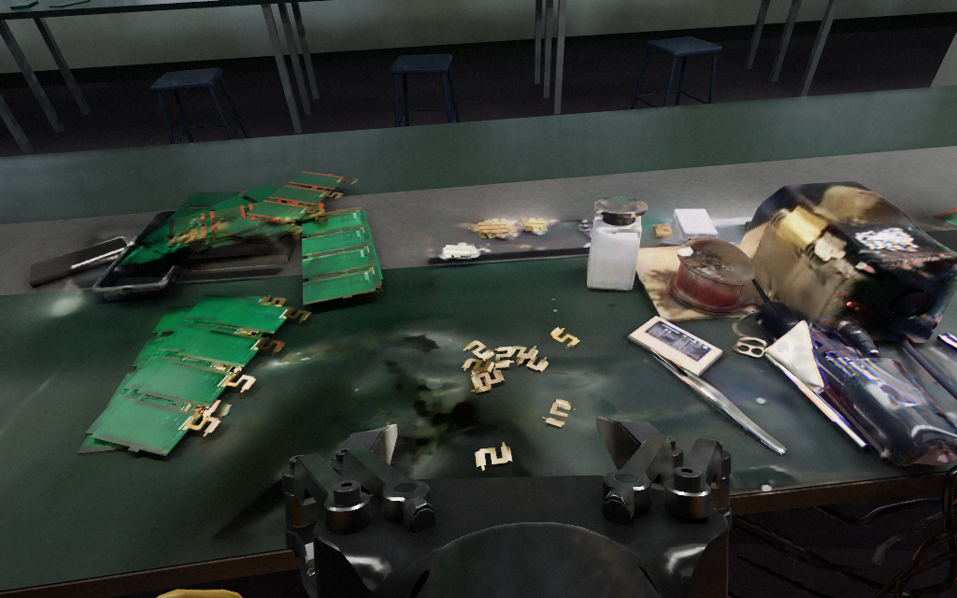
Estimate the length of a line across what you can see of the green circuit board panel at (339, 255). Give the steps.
True size ~ 8.0 cm
Edge pixels: (301, 264), (367, 250)
Apparent size = sqrt((367 - 301)**2 + (264 - 250)**2) = 67 px
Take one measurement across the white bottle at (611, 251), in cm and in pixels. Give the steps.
True size ~ 5.2 cm
Edge pixels: (589, 248), (638, 255)
Apparent size = sqrt((638 - 589)**2 + (255 - 248)**2) = 49 px
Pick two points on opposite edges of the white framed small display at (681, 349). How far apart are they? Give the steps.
True size ~ 7.6 cm
Edge pixels: (639, 327), (711, 365)
Apparent size = sqrt((711 - 639)**2 + (365 - 327)**2) = 81 px
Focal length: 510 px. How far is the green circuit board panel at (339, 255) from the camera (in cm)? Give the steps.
Depth = focal length * true size / apparent size = 510 * 8.0 / 67 = 60.9 cm
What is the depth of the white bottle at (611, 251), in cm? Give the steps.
Depth = focal length * true size / apparent size = 510 * 5.2 / 49 = 54.1 cm
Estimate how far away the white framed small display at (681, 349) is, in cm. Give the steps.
Depth = focal length * true size / apparent size = 510 * 7.6 / 81 = 47.9 cm
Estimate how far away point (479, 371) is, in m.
0.482
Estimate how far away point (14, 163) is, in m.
0.956
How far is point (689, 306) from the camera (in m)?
0.540
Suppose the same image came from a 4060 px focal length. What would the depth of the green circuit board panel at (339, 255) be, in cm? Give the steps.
Depth = focal length * true size / apparent size = 4060 * 8.0 / 67 = 484.8 cm
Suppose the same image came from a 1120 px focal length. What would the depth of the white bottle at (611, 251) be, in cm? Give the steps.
Depth = focal length * true size / apparent size = 1120 * 5.2 / 49 = 118.9 cm
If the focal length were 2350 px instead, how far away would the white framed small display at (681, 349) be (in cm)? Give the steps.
Depth = focal length * true size / apparent size = 2350 * 7.6 / 81 = 220.5 cm
